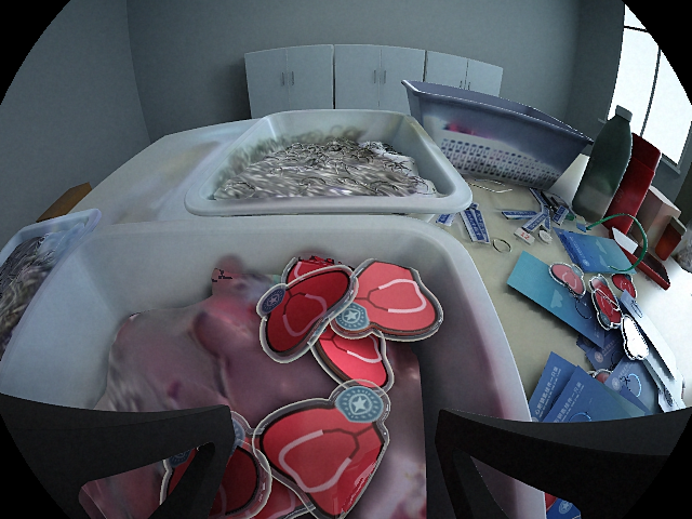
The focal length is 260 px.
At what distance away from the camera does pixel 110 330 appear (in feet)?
0.532

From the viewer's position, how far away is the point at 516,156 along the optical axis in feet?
1.181

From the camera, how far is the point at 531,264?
24.9 centimetres

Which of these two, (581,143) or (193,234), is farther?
(581,143)

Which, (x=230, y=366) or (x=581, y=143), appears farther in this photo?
(x=581, y=143)

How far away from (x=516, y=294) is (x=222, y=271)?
0.862ft

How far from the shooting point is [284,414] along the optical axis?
87 mm

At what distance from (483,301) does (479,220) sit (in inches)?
9.15

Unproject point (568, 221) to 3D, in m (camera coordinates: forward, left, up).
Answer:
(0.329, -0.380, 0.066)

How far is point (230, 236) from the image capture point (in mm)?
156

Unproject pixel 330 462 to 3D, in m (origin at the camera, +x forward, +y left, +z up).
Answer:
(0.074, 0.006, -0.072)

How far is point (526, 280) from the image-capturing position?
0.748 ft

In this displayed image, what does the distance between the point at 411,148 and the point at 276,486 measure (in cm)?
35.6

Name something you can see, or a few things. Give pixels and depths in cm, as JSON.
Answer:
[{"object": "loose red heart", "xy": [328, 458], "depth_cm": 7.4}, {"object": "water bottle", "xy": [614, 152], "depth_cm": 23.3}, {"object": "grey basket", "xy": [489, 124], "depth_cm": 32.6}]

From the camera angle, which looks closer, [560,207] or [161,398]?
[161,398]

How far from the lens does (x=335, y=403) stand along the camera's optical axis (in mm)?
91

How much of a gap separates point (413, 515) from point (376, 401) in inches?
2.25

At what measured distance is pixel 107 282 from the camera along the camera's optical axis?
0.540 feet
